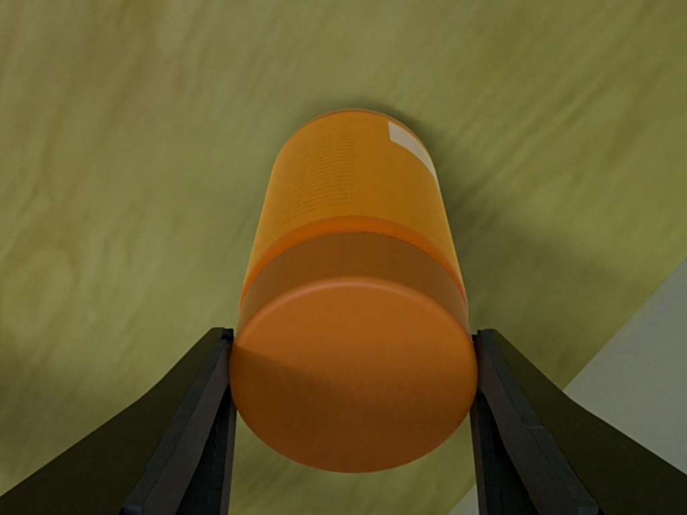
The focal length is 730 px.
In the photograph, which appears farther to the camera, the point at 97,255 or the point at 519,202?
the point at 97,255

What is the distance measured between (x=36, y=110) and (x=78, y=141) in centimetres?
1.8

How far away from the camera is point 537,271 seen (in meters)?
0.284

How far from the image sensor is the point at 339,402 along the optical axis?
146 millimetres

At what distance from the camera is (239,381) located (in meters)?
0.144

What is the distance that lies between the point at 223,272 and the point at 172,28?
0.318ft

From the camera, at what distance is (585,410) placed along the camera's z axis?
11.4 centimetres

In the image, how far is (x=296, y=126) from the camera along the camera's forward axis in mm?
260

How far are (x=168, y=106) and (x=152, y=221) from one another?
4.8 cm

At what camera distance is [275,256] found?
6.01 inches

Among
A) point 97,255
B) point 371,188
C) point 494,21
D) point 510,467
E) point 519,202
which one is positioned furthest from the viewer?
point 97,255

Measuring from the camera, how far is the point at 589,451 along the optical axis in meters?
0.102

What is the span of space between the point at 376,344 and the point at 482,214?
0.145 metres

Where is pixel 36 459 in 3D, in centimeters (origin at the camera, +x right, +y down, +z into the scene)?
(-15.0, 9.9, 35.6)

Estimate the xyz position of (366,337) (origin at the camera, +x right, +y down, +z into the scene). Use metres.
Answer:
(0.004, 0.015, 0.138)

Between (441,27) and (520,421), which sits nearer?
(520,421)

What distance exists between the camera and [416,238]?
0.499 ft

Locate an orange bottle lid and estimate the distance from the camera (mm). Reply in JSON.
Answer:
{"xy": [338, 374], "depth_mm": 143}
